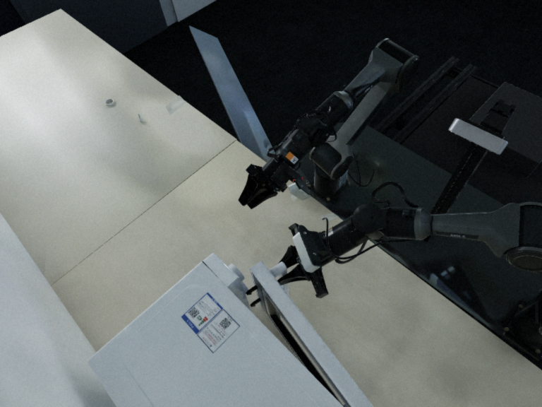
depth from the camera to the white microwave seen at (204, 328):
0.673 m
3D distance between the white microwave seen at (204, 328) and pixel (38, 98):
1.265 m
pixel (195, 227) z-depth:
1.086 m
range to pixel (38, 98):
1.441 m
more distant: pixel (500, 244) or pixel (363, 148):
pixel (363, 148)
